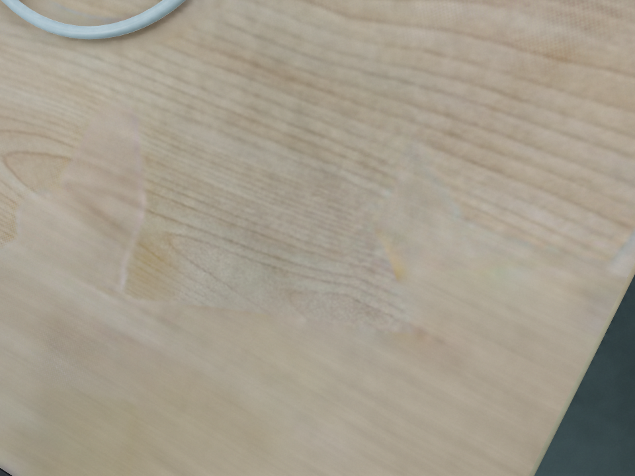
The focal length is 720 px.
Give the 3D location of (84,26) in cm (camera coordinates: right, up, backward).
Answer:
(-9.9, 9.0, -31.2)

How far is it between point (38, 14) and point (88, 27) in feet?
0.087

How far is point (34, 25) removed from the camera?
1.049 feet

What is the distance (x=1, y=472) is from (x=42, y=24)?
539 mm

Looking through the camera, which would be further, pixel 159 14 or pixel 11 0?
pixel 11 0

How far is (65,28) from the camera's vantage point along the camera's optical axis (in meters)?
0.313

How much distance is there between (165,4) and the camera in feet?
0.974

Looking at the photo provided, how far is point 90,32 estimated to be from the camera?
0.309 m

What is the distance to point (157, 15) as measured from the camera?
29.9 cm

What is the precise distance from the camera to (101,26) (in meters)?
0.307

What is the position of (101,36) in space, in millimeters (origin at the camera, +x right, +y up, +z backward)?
(-91, 85, -308)

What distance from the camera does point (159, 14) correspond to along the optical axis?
0.299 m

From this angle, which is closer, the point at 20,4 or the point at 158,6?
the point at 158,6

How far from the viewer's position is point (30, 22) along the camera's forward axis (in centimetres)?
32.0

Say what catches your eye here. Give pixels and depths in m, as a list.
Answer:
- white wire hook stand (102, 33): 0.307 m
